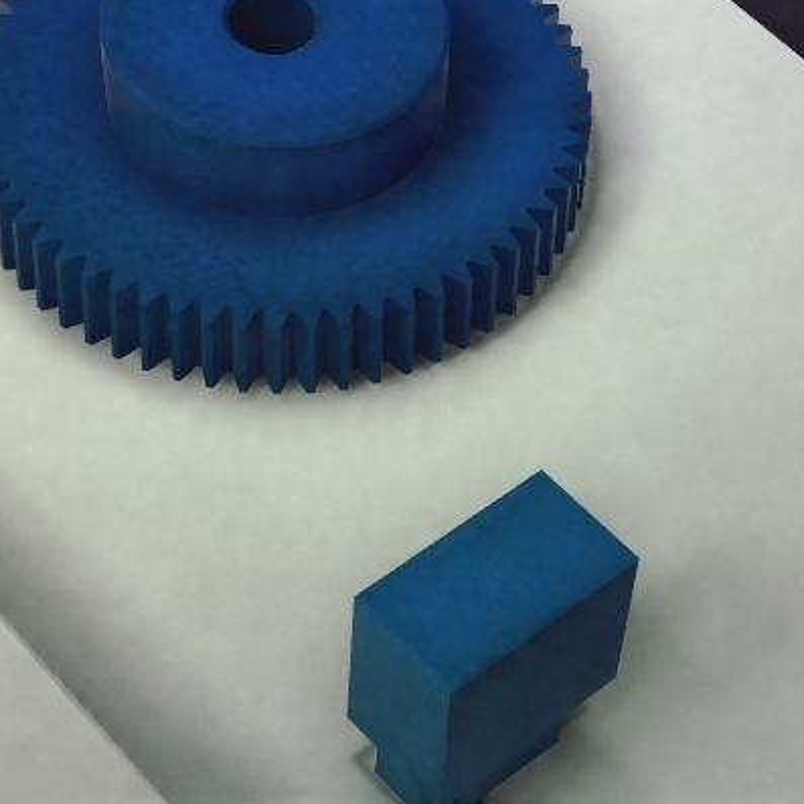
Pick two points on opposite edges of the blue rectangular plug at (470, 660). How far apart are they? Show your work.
Physical size ≈ 2.8 cm
Endpoints: (364, 733), (631, 551)
Size in the image = √((631 − 364)² + (733 − 551)²) = 323 px
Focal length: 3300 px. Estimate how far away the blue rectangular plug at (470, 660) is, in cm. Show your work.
Depth = focal length × physical size ÷ size in the image = 3300 × 2.8 ÷ 323 = 28.6 cm
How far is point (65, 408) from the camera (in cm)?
31.2
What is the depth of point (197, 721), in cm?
29.0
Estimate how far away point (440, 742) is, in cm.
26.8
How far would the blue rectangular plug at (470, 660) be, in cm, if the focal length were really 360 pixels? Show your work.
Depth = focal length × physical size ÷ size in the image = 360 × 2.8 ÷ 323 = 3.1 cm
